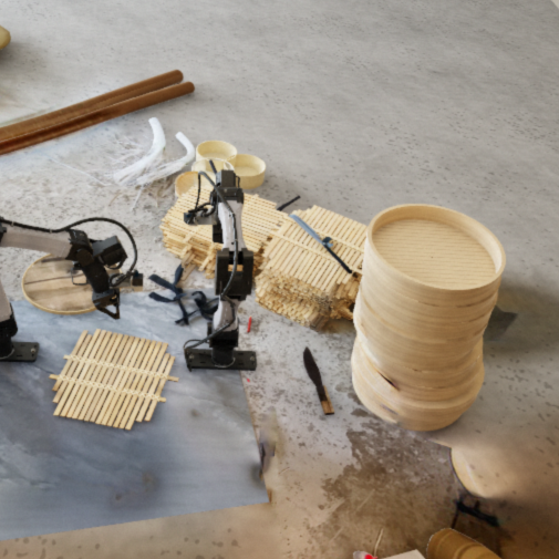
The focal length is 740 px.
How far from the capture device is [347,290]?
2262 millimetres

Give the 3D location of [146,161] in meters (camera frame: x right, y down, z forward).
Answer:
(-0.514, -0.458, 2.871)

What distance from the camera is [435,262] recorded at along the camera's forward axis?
1883mm

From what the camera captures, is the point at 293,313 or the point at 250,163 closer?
the point at 293,313

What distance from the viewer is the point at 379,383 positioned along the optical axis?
202.7cm

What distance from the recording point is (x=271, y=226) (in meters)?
2.501

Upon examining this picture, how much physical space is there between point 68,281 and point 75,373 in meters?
0.388

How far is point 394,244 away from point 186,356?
2.211ft

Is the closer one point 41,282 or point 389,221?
point 389,221

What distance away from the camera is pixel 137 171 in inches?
111.94

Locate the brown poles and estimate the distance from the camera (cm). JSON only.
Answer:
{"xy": [44, 124], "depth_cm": 301.7}

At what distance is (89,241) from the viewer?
197.4 cm

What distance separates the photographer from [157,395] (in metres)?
2.048

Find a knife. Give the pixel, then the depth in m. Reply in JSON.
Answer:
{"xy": [327, 406], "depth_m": 2.078}

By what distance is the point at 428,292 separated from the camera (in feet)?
5.754

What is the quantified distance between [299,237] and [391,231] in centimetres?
42.9

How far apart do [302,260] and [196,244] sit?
390 millimetres

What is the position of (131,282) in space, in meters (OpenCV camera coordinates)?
(-0.410, 0.009, 2.065)

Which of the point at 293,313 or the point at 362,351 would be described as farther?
the point at 293,313

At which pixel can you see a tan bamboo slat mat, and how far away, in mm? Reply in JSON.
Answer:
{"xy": [142, 372], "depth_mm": 2104}
